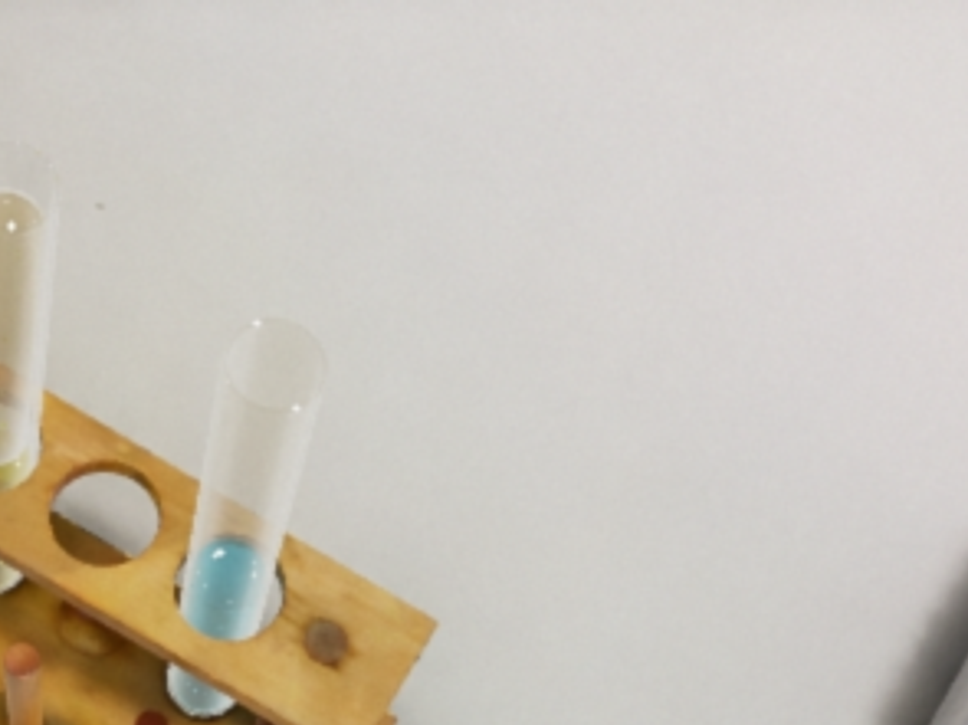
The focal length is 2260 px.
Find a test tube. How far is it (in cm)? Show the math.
Location: (244, 441)
Edge pixels: (204, 471), (294, 486)
Span in the image = √((294 - 204)² + (486 - 471)²) = 91 px
True span ≈ 1.6 cm
Depth = focal length · true span / span in the image = 2260 · 1.6 / 91 = 39.7 cm
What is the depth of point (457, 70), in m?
0.60
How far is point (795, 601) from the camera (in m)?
0.58
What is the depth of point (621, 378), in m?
0.59
